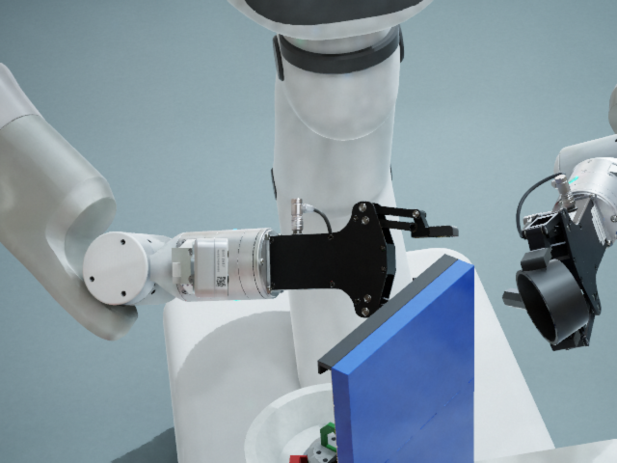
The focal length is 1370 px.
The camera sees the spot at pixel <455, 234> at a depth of 1045 millimeters.
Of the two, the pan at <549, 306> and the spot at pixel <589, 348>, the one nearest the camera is the pan at <549, 306>.
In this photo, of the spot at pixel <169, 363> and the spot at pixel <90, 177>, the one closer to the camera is the spot at pixel <90, 177>.
